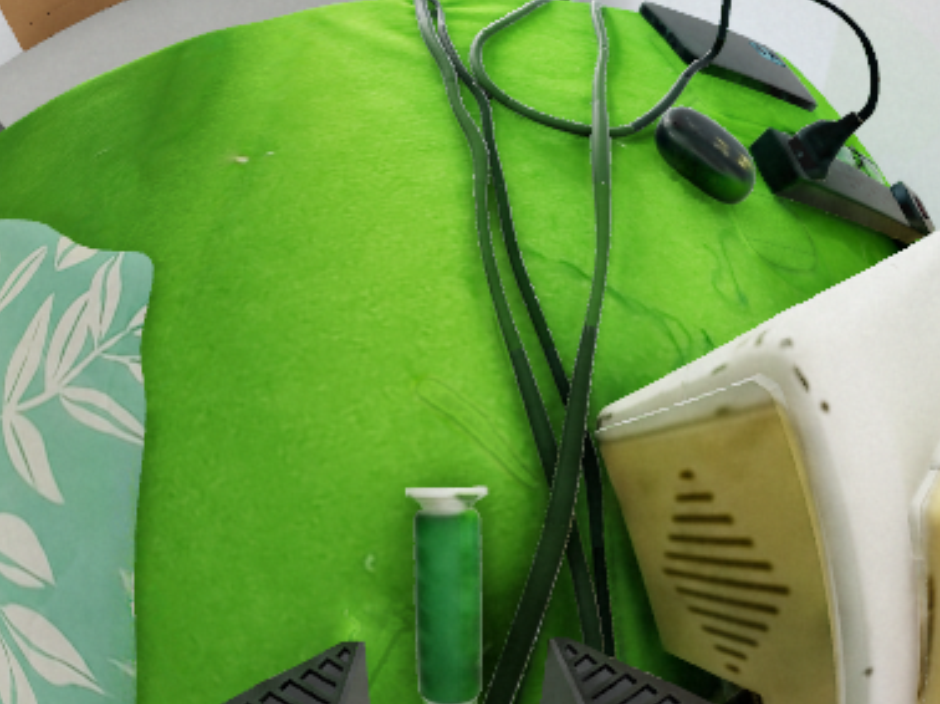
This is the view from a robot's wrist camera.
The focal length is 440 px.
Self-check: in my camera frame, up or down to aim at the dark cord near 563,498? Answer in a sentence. From the wrist cam's viewpoint, getting the tool on the dark cord near 563,498 means going up.
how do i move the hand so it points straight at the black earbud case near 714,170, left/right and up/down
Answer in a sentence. In the wrist camera view, aligning the jaws with the black earbud case near 714,170 takes a move of 12.0 cm to the right and 16.0 cm up.
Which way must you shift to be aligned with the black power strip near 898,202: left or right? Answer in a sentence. To center on the black power strip near 898,202, the arm must translate right.
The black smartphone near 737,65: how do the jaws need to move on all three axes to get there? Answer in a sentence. Reaching the black smartphone near 737,65 means the fingers travel 21.8 cm to the right, 29.9 cm up and 13.6 cm forward.
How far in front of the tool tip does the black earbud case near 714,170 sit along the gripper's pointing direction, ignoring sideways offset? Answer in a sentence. The black earbud case near 714,170 lies ahead of the gripper tips, along the gripper axis, by 7.8 cm.
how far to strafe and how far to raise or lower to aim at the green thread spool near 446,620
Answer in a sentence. The alignment correction needed for the green thread spool near 446,620 in the tool frame is 0.2 cm to the left and 0.5 cm up.
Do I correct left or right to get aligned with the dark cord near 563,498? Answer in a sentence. Relative to my fingers, the dark cord near 563,498 is on my right.
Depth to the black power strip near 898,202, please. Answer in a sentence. The depth at the black power strip near 898,202 is 19.4 cm.
